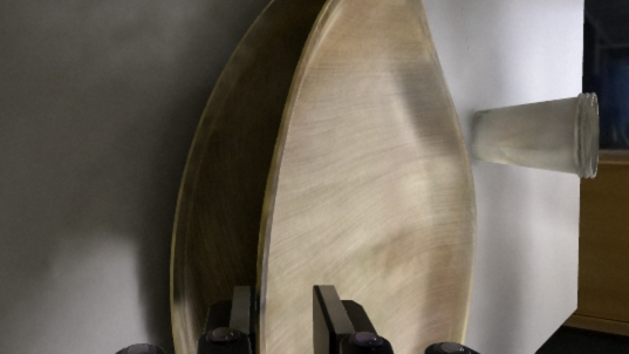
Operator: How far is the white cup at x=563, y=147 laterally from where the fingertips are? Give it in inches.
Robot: Right 10 in
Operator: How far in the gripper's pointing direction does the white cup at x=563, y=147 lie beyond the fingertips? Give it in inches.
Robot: Roughly 12 in
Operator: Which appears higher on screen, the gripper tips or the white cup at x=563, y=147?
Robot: The white cup at x=563, y=147
